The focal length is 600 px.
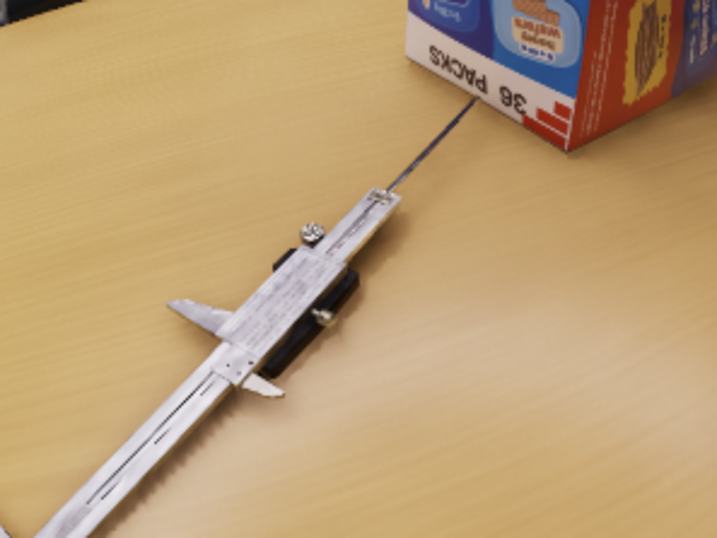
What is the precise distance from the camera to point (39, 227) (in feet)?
1.01

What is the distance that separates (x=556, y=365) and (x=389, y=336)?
0.07 metres

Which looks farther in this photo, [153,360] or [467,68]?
[467,68]

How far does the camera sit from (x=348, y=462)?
0.20 m

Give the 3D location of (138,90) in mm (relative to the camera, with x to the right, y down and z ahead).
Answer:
(-170, -139, 428)

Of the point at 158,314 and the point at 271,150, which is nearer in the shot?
the point at 158,314

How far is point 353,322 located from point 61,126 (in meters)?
0.29

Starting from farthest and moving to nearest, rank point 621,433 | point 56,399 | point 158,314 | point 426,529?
point 158,314 → point 56,399 → point 621,433 → point 426,529

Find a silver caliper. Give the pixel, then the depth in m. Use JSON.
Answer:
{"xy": [286, 310], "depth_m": 0.239}

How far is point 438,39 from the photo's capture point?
1.238 feet

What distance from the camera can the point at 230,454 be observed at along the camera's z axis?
0.21 m

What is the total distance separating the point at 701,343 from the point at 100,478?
0.25 m

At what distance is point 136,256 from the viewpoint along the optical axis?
28.7 centimetres

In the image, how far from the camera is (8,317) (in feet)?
0.85

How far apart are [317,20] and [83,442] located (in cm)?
42.4

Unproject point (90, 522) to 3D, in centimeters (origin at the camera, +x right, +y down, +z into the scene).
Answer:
(-9.1, 8.9, 17.9)

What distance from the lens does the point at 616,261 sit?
269 mm

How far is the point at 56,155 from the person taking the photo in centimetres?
36.7
